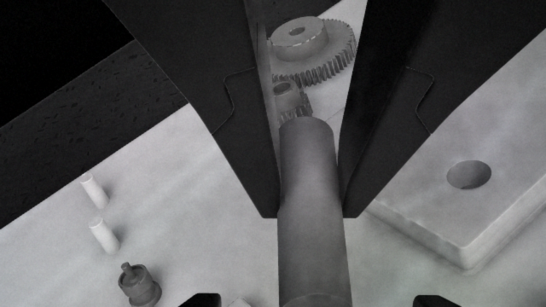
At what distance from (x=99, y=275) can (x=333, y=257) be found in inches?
7.71

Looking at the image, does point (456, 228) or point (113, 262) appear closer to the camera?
point (456, 228)

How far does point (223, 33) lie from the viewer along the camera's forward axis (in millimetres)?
94

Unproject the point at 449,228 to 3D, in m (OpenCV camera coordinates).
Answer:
(0.064, 0.027, 0.234)

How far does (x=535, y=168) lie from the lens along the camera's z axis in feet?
0.798

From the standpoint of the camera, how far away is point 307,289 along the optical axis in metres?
0.122

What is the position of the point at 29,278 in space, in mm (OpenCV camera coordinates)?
(-118, 61, 312)

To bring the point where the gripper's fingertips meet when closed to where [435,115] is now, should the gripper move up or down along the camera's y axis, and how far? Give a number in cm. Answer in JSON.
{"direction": "up", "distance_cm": 3.6}

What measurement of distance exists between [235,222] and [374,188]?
16.8 cm

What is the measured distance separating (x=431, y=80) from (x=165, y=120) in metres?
0.297

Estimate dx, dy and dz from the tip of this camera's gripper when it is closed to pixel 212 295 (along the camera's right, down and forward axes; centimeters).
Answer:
(-1.7, -0.6, -0.5)

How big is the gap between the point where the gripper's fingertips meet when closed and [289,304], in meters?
0.015

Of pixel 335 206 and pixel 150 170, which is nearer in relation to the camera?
pixel 335 206

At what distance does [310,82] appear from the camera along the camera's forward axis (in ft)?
1.194

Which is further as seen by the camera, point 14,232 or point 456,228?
point 14,232

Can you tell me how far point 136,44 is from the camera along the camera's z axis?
502 millimetres

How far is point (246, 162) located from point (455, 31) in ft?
0.158

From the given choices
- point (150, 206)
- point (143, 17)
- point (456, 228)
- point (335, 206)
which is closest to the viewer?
point (143, 17)

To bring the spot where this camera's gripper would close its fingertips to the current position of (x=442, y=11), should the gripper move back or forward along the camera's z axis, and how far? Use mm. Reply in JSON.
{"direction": "back", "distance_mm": 18}

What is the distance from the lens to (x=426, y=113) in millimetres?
111

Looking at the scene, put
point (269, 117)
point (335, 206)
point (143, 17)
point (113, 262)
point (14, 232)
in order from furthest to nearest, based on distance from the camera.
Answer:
point (14, 232) > point (113, 262) > point (335, 206) > point (269, 117) > point (143, 17)

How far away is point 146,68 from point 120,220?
16.9 cm

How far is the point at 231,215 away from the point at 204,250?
0.022 m

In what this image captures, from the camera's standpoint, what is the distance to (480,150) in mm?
260

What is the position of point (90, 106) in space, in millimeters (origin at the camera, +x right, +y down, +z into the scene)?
(-126, -33, 445)

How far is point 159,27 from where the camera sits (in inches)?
3.66

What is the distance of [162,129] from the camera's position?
38.1 cm
